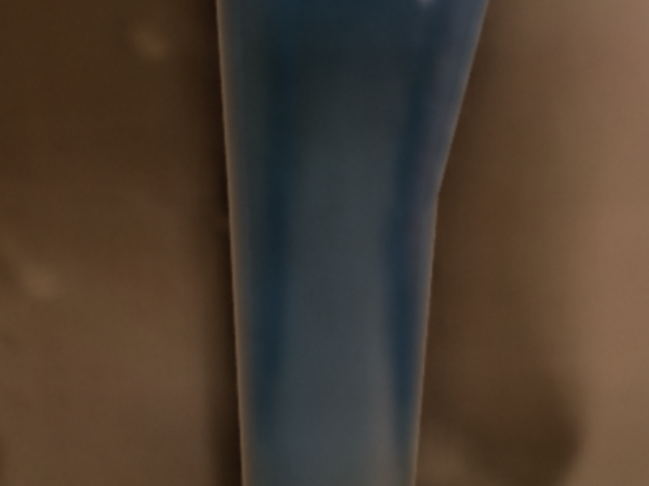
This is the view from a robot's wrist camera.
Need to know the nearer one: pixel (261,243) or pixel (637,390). Pixel (261,243).
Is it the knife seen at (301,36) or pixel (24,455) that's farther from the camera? Pixel (24,455).
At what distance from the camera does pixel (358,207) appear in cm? Roughly 8.1 centimetres.
